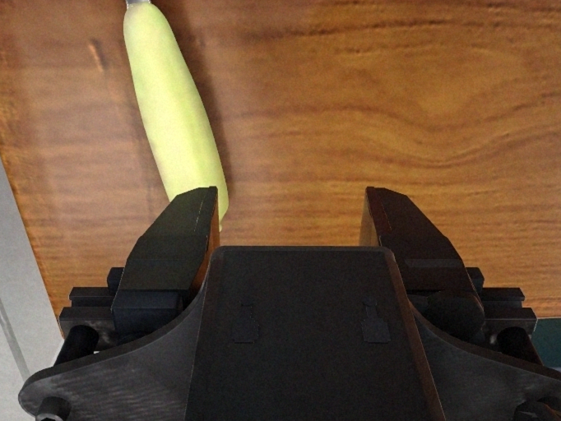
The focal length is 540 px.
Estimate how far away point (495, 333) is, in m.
0.115
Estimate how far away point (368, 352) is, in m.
0.065
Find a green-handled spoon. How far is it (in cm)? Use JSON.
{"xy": [198, 160], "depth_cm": 19.4}
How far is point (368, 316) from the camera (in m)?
0.070
